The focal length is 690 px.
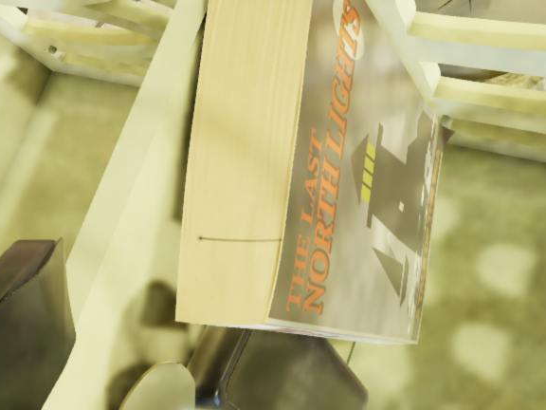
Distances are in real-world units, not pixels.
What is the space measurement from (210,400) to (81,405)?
0.046 meters

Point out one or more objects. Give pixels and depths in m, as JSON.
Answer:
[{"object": "book", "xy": [338, 201], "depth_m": 0.209}]

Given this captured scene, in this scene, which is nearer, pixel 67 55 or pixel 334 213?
pixel 334 213

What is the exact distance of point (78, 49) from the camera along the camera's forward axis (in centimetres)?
47.8

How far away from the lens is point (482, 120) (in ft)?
1.148

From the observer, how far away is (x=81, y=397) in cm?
19.1

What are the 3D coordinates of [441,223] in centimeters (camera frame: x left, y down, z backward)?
(-9.5, 1.0, -38.5)

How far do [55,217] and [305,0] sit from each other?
1.199 feet

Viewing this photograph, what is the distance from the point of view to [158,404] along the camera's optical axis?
0.701 feet

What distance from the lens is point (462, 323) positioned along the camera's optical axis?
14.28 inches

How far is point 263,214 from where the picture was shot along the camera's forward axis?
17.4cm

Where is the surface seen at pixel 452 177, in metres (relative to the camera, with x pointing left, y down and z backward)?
(-0.103, -0.016, -0.391)

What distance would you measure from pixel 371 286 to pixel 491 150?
176 millimetres

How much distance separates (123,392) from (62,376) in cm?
2.9

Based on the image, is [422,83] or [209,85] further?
[422,83]

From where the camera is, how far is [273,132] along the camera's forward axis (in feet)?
0.583

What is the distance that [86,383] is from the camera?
19.2 centimetres

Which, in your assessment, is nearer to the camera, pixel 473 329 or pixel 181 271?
pixel 181 271
